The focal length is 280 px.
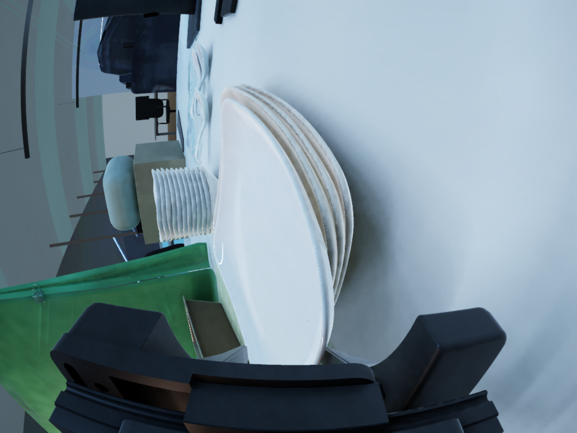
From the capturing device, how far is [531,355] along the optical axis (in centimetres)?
8.0

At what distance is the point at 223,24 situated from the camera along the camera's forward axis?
0.395 m

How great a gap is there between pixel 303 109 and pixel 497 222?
17.3cm

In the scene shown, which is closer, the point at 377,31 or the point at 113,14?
the point at 377,31

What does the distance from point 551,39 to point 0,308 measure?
38.68 inches

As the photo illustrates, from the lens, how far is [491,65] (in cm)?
8.5

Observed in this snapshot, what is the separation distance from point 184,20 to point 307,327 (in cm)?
112.9

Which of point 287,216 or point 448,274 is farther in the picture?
point 287,216

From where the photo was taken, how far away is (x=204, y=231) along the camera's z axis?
1.558ft

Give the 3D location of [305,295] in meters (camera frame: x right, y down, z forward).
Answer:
(0.011, 0.049, 0.169)

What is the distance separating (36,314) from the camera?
48.8cm

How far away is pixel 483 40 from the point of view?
84mm

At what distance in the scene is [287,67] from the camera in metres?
0.235

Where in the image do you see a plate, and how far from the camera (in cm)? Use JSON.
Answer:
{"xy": [263, 272], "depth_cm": 24.4}

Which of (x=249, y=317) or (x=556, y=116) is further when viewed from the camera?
(x=249, y=317)

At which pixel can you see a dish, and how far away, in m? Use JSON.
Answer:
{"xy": [175, 182], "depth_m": 0.431}

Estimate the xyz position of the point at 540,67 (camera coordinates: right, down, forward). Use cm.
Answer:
(9.8, -5.8, 6.5)

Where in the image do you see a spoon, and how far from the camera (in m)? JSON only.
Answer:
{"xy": [203, 102], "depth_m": 0.495}

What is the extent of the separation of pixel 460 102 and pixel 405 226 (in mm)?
73

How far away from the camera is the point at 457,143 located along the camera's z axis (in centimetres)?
11.0
